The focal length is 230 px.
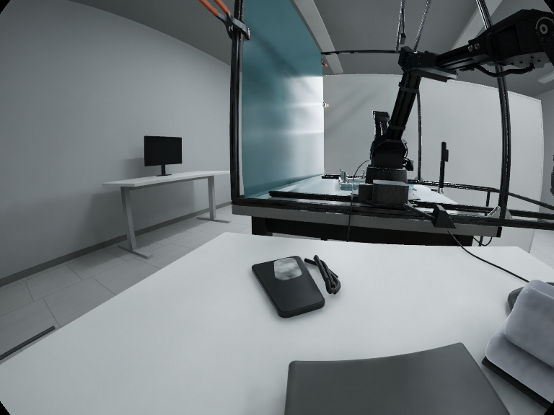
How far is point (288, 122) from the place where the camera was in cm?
98.5

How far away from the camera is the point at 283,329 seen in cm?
18.8

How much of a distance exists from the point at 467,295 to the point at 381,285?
0.116 m

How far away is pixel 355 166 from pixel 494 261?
66.32 inches

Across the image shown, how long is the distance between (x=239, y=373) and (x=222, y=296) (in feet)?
0.362

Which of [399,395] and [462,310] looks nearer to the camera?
[399,395]

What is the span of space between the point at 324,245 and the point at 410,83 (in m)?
0.408

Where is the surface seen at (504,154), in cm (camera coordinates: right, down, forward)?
(55.8, -13.0, 36.5)

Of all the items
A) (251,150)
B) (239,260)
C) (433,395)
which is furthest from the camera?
(251,150)

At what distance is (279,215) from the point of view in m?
0.621

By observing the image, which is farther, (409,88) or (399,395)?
(409,88)

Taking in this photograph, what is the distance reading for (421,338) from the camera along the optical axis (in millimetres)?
154

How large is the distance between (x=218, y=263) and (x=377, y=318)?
22.5cm

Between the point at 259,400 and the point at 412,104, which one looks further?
the point at 412,104

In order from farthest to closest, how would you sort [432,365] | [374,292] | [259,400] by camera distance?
[374,292] > [259,400] > [432,365]

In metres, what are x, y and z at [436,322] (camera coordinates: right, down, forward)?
(0.155, 0.112, 0.170)

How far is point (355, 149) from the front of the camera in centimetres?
183.7

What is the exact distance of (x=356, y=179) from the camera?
4.150 feet

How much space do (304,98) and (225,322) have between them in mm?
1237

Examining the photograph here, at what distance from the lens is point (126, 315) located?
0.608ft

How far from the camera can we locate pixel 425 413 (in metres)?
0.063

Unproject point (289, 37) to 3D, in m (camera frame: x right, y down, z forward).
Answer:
(0.061, -0.820, 0.917)

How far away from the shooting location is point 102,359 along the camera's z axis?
121mm
